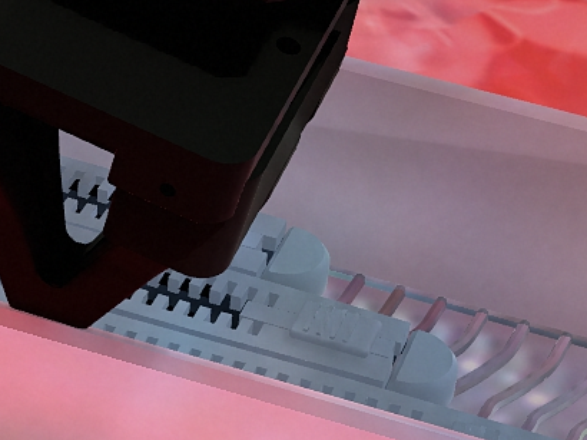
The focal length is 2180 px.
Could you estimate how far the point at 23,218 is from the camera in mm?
396

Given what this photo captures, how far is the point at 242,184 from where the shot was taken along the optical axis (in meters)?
0.321

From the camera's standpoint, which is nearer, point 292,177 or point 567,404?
point 567,404

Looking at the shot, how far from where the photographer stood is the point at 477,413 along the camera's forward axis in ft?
1.575

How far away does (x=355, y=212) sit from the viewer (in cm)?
51.0

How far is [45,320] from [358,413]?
0.063 metres

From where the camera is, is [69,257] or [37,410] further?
[37,410]

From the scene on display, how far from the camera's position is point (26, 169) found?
395mm

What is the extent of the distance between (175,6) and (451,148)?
0.578 feet

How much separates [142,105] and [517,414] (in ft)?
0.616

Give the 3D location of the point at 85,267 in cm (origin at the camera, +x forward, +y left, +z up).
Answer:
(40.0, 3.8, -0.9)

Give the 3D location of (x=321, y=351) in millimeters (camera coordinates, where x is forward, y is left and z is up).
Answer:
(466, -6, -28)

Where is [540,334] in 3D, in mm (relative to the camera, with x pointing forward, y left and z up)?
(498, -57, -26)

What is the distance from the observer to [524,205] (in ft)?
1.633

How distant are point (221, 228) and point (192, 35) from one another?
30mm

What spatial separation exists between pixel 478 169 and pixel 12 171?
0.143 m

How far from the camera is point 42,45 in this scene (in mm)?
321

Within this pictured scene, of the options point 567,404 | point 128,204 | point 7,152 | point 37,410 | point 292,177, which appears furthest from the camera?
point 292,177

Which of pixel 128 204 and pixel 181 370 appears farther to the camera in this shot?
pixel 181 370

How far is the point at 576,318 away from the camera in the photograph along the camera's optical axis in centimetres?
50.4

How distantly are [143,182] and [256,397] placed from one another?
0.097 m

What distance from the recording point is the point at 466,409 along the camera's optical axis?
0.481 m

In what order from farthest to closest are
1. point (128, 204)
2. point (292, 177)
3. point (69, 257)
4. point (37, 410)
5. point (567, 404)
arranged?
point (292, 177) → point (567, 404) → point (37, 410) → point (69, 257) → point (128, 204)
